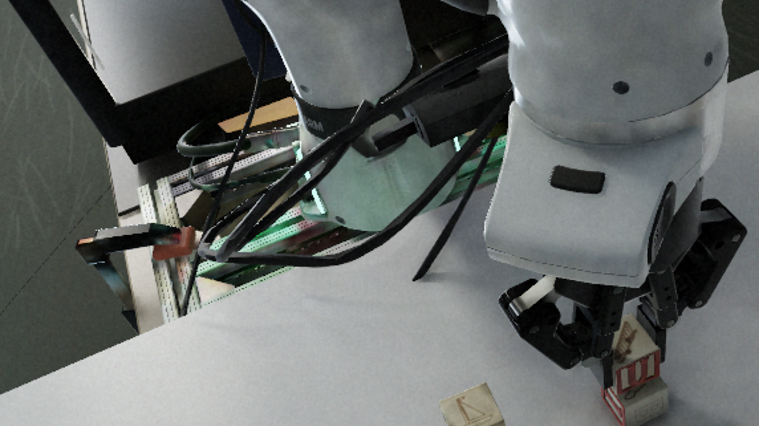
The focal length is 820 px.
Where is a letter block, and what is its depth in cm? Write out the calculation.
Location: (636, 344)
Edges: (636, 320), (636, 387)
Span in pixels = 387 − 320 = 67 px
Physical span ≈ 4.0 cm
Distance = focal length × physical span ÷ span in pixels = 820 × 4.0 ÷ 67 = 49.0 cm
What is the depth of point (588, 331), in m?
0.46
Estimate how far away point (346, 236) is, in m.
0.86
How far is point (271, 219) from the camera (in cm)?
40.9
